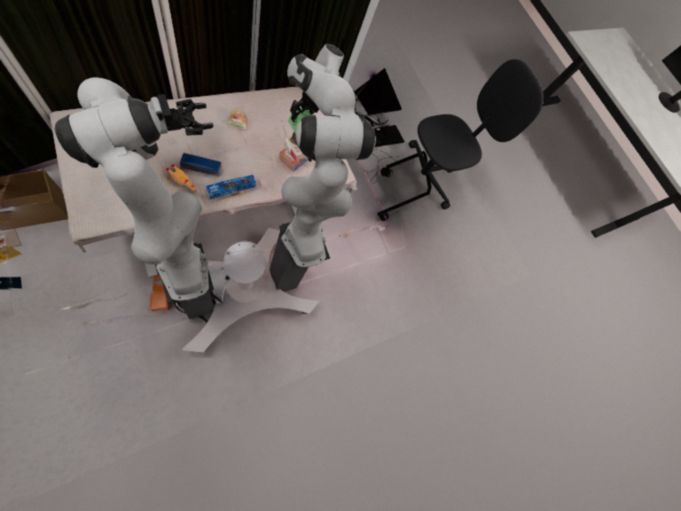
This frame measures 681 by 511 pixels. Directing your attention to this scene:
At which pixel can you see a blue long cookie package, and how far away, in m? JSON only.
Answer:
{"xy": [244, 183], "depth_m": 1.546}

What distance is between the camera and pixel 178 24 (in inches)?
64.81

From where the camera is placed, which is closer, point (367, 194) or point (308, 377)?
point (308, 377)

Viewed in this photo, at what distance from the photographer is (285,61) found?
2179 millimetres

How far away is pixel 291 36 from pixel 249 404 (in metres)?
2.078

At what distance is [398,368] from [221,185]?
4.958ft

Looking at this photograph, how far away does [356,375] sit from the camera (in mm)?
2137

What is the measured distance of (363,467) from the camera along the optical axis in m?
1.969

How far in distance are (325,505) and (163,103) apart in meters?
2.016

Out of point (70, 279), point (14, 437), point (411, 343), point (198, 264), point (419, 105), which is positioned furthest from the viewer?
point (419, 105)

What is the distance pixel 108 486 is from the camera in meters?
1.651

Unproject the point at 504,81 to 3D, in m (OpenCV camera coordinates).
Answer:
(1.006, -1.066, 2.167)

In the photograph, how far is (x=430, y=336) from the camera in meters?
2.359

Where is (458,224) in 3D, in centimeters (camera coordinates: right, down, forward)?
(92.3, -23.9, 276.1)

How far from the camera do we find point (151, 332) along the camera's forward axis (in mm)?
1925

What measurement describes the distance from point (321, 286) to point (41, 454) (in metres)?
1.584

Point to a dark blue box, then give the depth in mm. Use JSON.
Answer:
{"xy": [196, 165], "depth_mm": 1519}

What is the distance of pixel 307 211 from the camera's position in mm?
1350

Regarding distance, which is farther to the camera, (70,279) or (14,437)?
(70,279)
